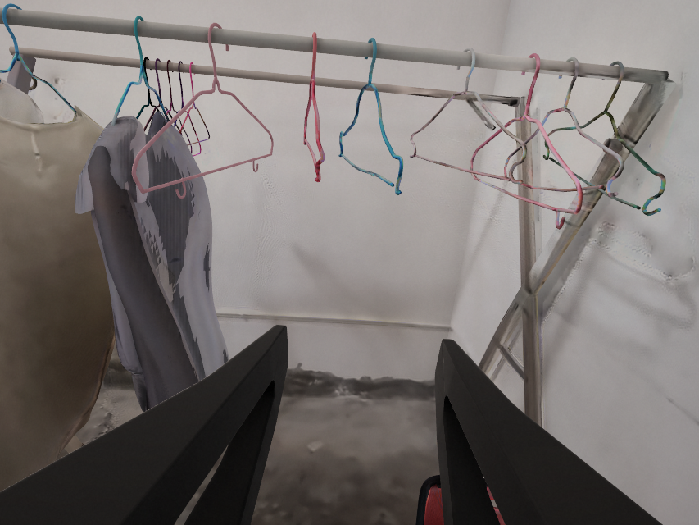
The metal clothes rack @ x=528, y=289 lies at roughly 39.9 inches from the camera.
Of the pink clothes hanger @ x=173, y=182 and the surface at x=212, y=377, the one farther from the camera is the pink clothes hanger @ x=173, y=182.
Of the surface at x=104, y=519 and the pale hanger @ x=468, y=92, the one sitting further away is the pale hanger @ x=468, y=92.
